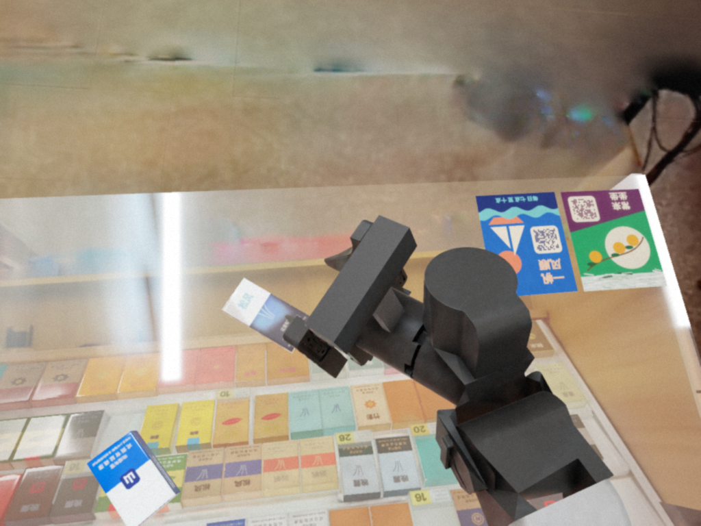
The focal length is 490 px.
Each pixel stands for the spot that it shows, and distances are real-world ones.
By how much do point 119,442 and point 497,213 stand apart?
1.779 feet

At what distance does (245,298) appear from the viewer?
1.969 feet

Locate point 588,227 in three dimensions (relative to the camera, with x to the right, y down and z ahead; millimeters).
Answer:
(332, -50, 691)

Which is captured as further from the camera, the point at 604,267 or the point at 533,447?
the point at 604,267

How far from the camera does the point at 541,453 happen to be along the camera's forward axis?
0.29m

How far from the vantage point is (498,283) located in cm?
30.2

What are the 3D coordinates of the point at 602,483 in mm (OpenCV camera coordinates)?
(143, 125, 282)

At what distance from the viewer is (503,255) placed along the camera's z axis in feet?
2.18

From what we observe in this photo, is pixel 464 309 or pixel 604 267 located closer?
pixel 464 309

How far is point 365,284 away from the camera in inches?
12.46

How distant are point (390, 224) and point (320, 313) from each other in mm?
75

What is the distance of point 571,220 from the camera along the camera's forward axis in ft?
2.27

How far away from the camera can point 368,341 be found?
38.5 cm

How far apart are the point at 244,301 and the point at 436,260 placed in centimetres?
33.6

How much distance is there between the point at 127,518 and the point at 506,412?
0.42 metres

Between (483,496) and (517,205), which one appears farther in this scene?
(517,205)

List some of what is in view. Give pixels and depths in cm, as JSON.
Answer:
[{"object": "green qr code sign", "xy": [597, 231], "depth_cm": 69.0}, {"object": "blue qr code sign", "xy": [527, 238], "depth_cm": 67.5}]

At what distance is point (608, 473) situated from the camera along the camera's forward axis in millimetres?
284
